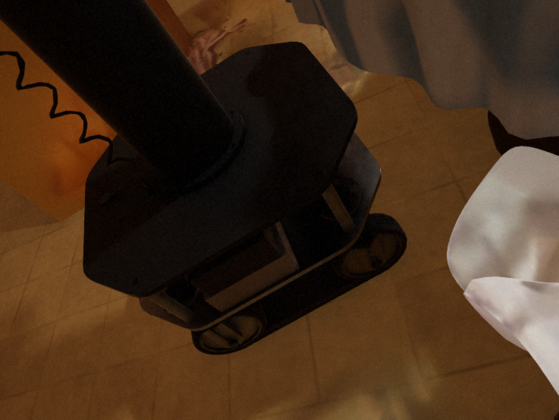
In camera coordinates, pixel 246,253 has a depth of 62.1 centimetres.
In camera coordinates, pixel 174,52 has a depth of 59.3 centimetres.
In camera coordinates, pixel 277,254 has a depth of 64.5 centimetres.
